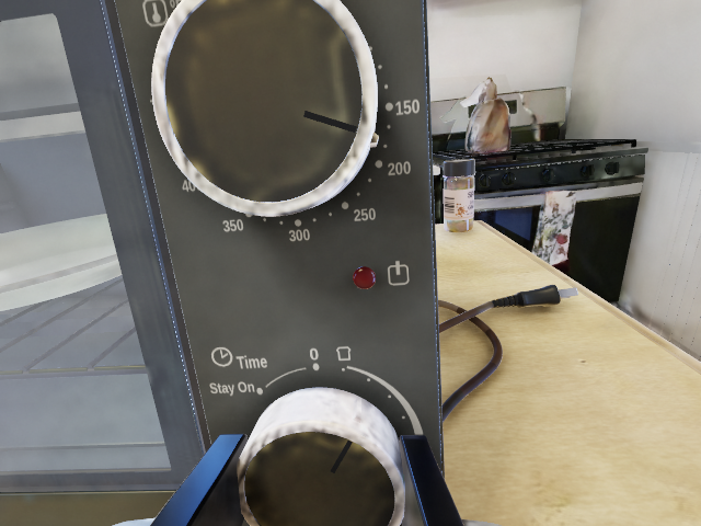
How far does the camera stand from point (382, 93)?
74mm

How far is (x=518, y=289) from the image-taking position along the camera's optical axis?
0.31m

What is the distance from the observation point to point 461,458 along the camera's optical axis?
16.0 cm

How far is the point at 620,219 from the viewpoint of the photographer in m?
1.35

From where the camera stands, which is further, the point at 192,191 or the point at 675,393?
the point at 675,393

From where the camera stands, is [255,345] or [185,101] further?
[255,345]

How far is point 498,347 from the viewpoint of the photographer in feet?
0.73

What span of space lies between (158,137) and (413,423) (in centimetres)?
10.0

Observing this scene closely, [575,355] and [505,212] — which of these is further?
[505,212]

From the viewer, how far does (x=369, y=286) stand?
0.273ft

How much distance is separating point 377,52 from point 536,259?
0.37m

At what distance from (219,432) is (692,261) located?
169.8 centimetres

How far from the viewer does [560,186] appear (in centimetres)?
130.6

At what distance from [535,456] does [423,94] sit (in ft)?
0.56

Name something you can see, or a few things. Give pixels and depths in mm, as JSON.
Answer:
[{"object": "spice jar", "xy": [456, 208], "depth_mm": 482}, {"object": "bag", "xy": [484, 133], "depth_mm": 1333}, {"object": "power cord", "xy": [542, 297], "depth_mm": 264}]

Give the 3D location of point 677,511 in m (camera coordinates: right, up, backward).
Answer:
(0.129, -0.098, -0.130)

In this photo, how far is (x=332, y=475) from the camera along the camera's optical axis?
7.7 cm

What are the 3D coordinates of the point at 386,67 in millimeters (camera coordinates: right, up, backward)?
(8, 43, -73)
